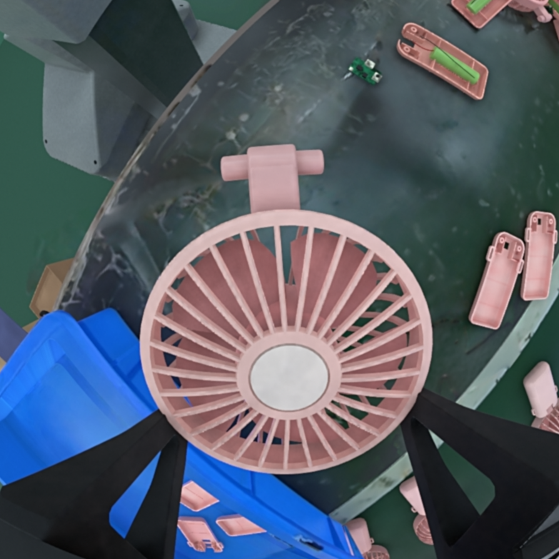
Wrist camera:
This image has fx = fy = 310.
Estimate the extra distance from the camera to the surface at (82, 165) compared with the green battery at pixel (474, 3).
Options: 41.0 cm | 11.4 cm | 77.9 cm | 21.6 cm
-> 41.0 cm
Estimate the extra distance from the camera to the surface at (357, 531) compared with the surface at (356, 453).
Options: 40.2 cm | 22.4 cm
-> 22.4 cm
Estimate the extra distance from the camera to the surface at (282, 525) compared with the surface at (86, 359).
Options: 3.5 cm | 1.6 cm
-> 3.5 cm
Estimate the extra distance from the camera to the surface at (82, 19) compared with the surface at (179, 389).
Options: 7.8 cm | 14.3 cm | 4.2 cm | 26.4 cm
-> 7.8 cm
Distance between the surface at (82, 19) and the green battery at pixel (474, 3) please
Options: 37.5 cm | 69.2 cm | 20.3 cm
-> 37.5 cm
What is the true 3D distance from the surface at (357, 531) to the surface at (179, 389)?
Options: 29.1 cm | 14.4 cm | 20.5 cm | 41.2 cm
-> 41.2 cm
